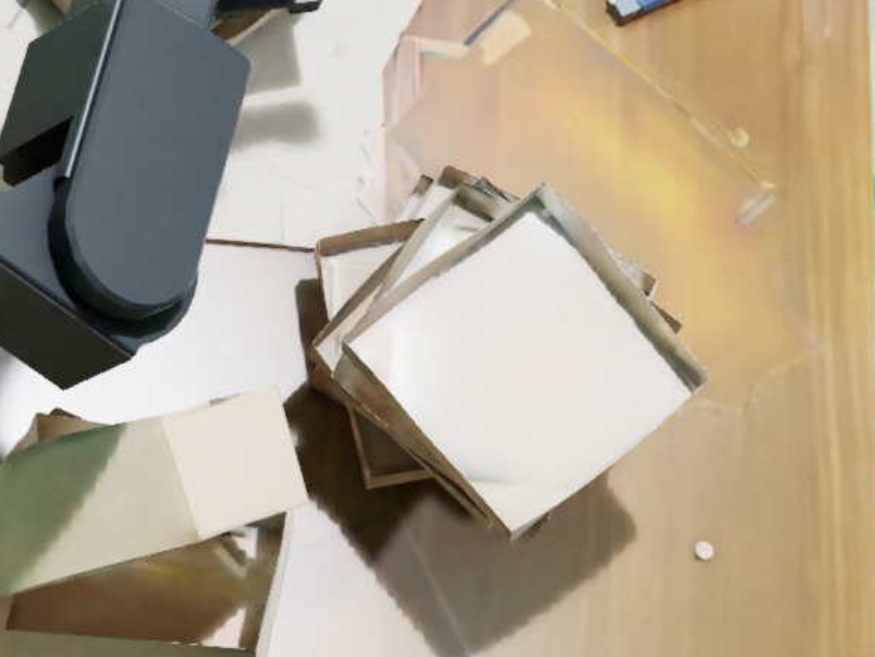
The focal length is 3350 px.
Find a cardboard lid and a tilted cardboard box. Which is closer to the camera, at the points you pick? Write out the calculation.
Cardboard lid: at (536, 312), depth: about 196.7 cm
Tilted cardboard box: at (99, 517), depth: about 173.9 cm
Depths: 173.9 < 196.7
Answer: tilted cardboard box
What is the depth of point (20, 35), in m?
2.091
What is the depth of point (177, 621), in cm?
188.5
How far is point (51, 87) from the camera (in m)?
1.690
